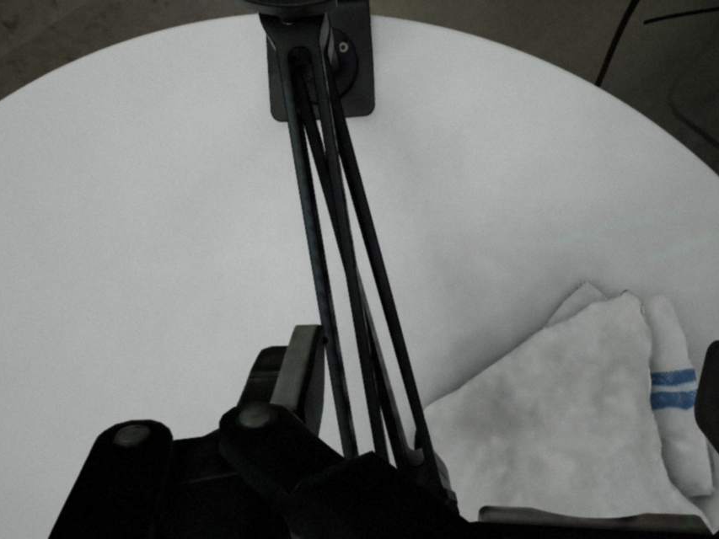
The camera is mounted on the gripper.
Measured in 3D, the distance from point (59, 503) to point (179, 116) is 31.9 centimetres.
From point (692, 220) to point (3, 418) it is 54.8 centimetres.
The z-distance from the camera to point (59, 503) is 54.3 centimetres.
